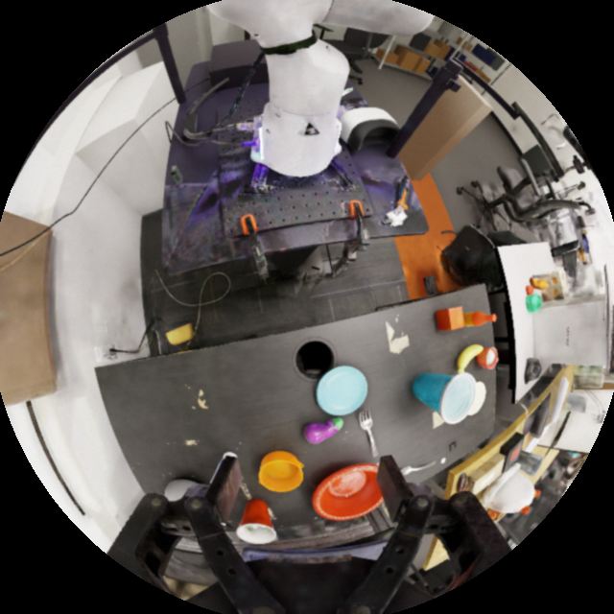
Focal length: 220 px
The estimated depth of the teal cup @ x=438, y=391 from the camera is 32.7 centimetres.
Between the red plastic cup @ x=257, y=513 and the yellow block @ x=185, y=331, the lens is nearest to the red plastic cup.
Measured from the camera, the red bowl @ x=356, y=496 is 37.5 centimetres away.
